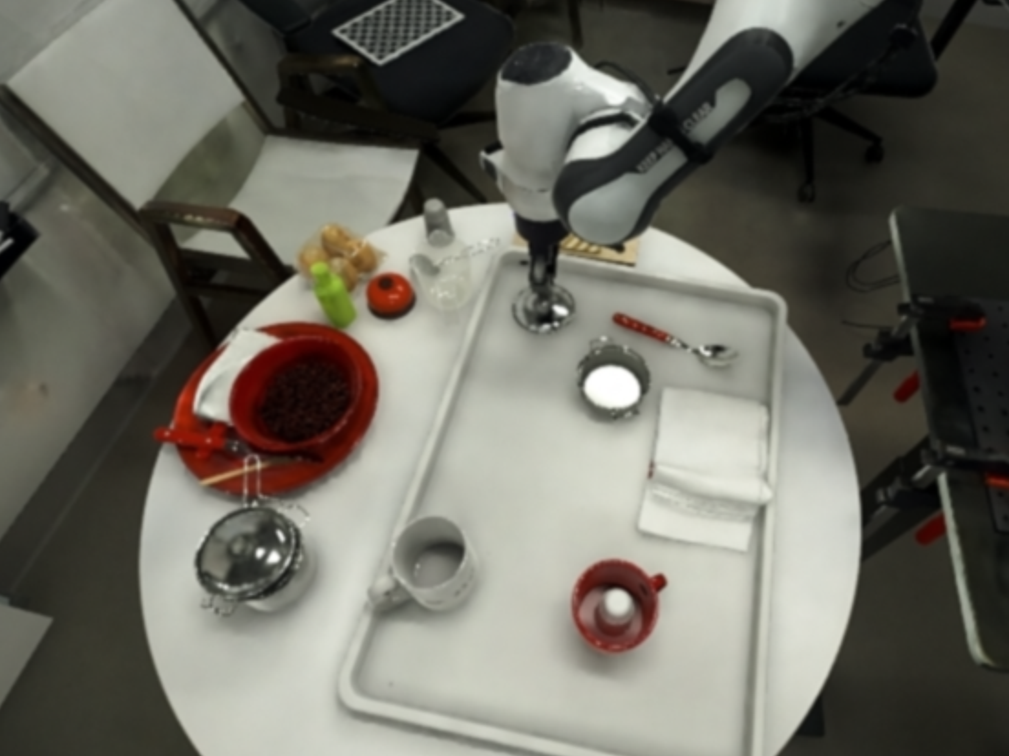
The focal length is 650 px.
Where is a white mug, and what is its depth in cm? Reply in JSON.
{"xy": [423, 554], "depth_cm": 77.1}
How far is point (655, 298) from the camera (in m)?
0.990
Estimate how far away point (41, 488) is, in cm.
145.4
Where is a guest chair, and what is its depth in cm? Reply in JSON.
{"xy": [165, 63], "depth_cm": 140.9}
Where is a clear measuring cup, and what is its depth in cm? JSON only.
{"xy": [441, 276], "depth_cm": 99.6}
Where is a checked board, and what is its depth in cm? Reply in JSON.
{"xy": [410, 10], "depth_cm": 171.9}
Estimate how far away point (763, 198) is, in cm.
215.3
